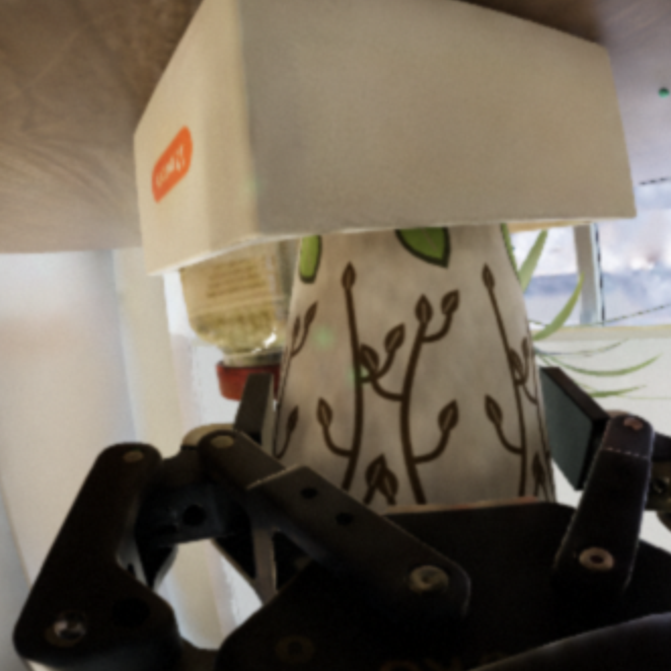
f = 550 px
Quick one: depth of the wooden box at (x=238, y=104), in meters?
0.096
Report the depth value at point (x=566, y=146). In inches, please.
5.5
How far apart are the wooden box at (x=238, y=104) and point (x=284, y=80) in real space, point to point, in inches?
0.4
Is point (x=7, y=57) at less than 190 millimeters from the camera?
yep
